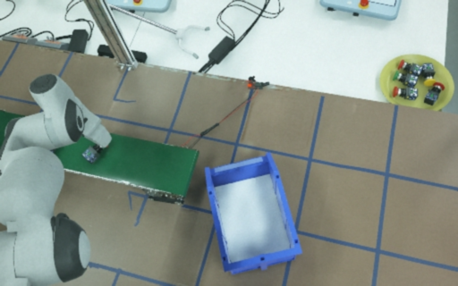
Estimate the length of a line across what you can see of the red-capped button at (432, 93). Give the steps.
Actual size ≈ 8.5 cm
Edge pixels: (426, 103), (440, 83)
Apparent size = √((440 − 426)² + (103 − 83)²) = 24 px
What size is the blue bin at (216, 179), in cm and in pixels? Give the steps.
Actual size ≈ 32.8 cm
Edge pixels: (239, 161), (265, 269)
Apparent size = √((265 − 239)² + (269 − 161)²) = 111 px
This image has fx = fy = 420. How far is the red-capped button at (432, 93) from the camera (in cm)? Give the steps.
Depth = focal length × actual size ÷ apparent size = 420 × 8.5 ÷ 24 = 148.8 cm
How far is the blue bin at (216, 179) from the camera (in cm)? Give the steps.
Depth = focal length × actual size ÷ apparent size = 420 × 32.8 ÷ 111 = 124.1 cm
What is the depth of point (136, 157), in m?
1.331
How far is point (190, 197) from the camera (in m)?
1.330
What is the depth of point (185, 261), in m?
1.244
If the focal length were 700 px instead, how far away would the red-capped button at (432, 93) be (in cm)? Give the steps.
Depth = focal length × actual size ÷ apparent size = 700 × 8.5 ÷ 24 = 247.9 cm
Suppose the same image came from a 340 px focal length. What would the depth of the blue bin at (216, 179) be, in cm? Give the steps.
Depth = focal length × actual size ÷ apparent size = 340 × 32.8 ÷ 111 = 100.5 cm
